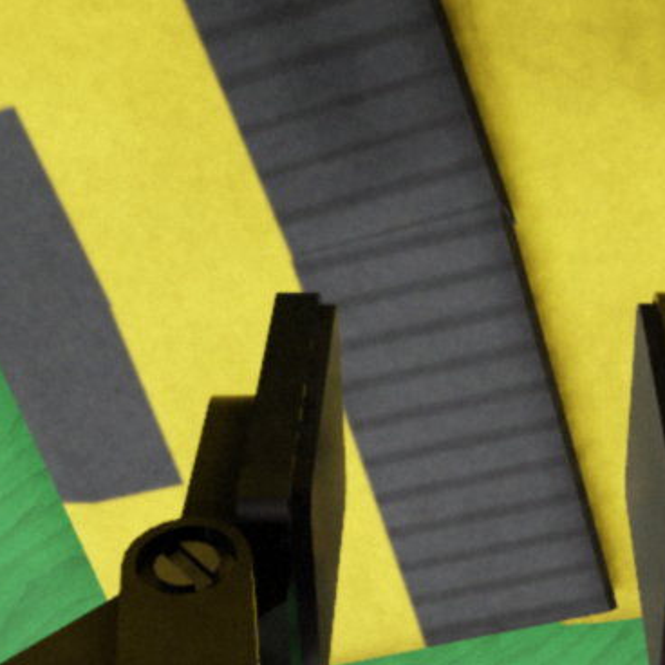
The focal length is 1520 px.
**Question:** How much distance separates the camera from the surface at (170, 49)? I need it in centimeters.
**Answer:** 20.5

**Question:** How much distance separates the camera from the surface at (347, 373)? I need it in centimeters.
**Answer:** 22.9

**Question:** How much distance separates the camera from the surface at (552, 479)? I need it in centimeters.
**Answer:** 23.5

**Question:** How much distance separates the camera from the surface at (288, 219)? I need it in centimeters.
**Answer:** 21.7

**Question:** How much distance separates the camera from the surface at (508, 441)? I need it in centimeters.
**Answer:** 23.2

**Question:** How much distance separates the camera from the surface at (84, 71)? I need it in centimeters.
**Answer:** 20.8

